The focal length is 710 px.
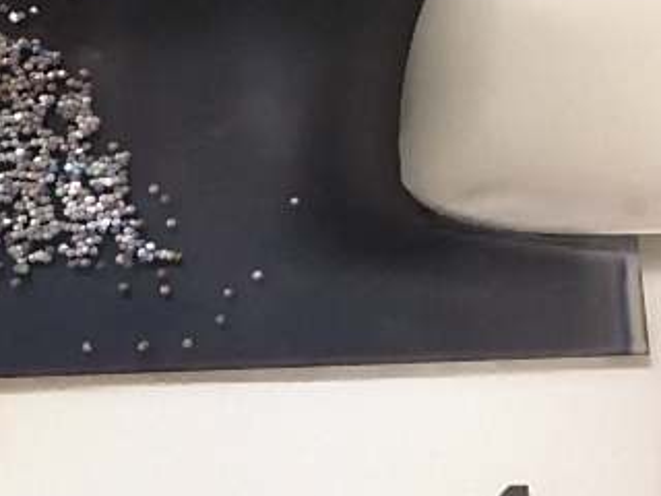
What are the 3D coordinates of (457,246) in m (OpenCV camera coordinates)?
(0.028, 0.000, 0.156)

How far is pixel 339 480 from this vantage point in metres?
0.164

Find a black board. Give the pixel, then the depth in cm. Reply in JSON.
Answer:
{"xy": [201, 50], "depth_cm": 18.4}

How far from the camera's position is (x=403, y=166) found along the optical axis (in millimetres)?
157

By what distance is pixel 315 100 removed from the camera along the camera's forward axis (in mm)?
172

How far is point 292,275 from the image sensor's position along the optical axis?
0.170 meters

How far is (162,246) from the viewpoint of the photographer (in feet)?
0.595

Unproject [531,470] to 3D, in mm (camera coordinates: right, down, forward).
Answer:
(42, 45, 149)

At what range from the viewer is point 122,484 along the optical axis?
0.592 ft

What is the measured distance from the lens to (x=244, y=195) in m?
0.176

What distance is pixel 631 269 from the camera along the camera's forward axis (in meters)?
0.142
